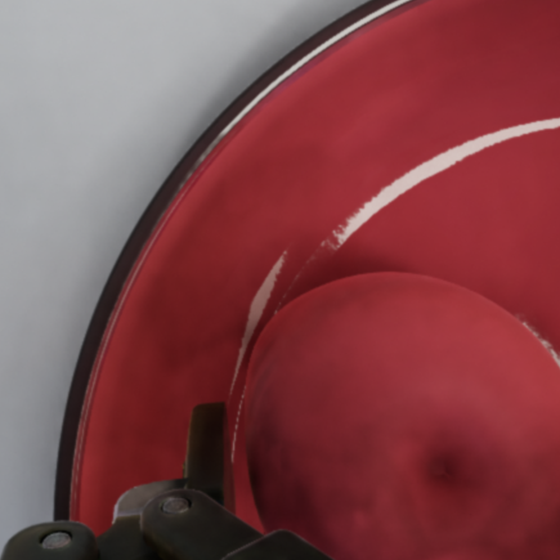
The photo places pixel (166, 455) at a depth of 22.0 cm.
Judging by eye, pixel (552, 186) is 23.0 cm from the camera.
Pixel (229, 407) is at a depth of 22.9 cm.
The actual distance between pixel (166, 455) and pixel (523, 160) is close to 10.9 cm.
